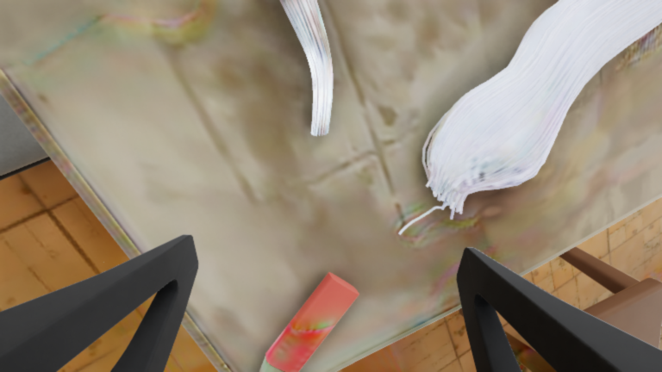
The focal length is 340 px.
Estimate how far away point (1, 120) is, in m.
0.531
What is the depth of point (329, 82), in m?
0.178
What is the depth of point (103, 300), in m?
0.071
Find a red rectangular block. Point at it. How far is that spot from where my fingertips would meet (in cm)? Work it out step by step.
Where the fingertips would meet: pixel (327, 255), depth ≈ 11.4 cm
Red rectangular block: pixel (291, 344), depth ≈ 21.2 cm
Ahead = object depth − fingertip depth = 21.2 − 11.4 = 9.8 cm
Right of the fingertips ≈ -2.3 cm
Down from the fingertips ≈ 7.6 cm
Straight-line distance = √(ahead² + right² + down²) = √(9.8² + (-2.3)² + 7.6²) = 12.6 cm
